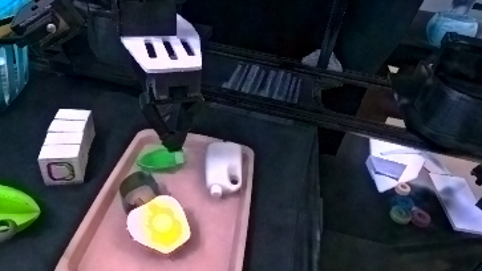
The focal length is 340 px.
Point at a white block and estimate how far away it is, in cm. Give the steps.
Location: (56, 157)
Endpoints: (60, 144), (62, 184)
Span in pixels = √((62 - 60)² + (184 - 144)²) = 40 px
Actual span ≈ 4.2 cm
Depth = focal length · actual span / span in pixels = 340 · 4.2 / 40 = 35.7 cm
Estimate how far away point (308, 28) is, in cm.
64.2
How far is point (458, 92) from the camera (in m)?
0.444
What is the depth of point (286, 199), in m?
0.378
